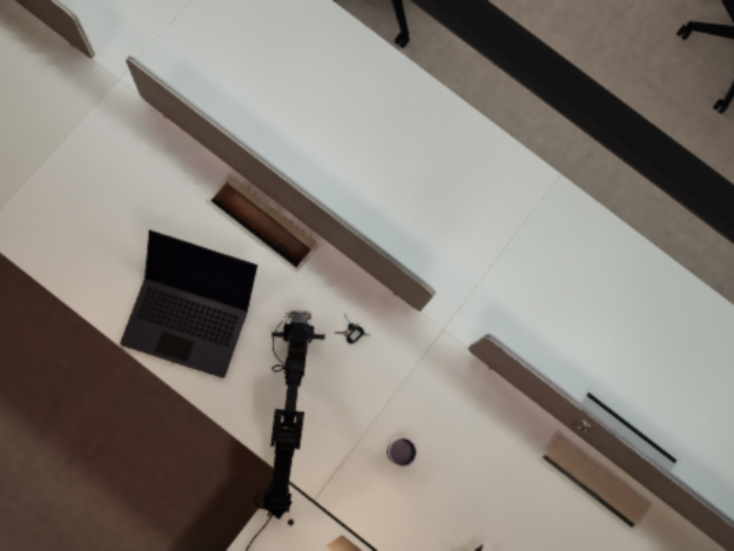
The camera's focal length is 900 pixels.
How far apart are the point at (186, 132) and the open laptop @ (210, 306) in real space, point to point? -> In the real scene, the point at (186, 132) and the open laptop @ (210, 306) are separated by 2.0 feet, point to point.
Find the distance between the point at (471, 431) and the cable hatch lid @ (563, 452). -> The segment joining the point at (471, 431) and the cable hatch lid @ (563, 452) has a length of 1.0 feet.
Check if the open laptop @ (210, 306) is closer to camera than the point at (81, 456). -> Yes
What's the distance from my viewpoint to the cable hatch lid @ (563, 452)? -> Along the camera's viewing axis, the cable hatch lid @ (563, 452) is 9.8 feet out.
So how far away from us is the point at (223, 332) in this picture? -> As far as I can tell, the point at (223, 332) is 9.7 feet from the camera.
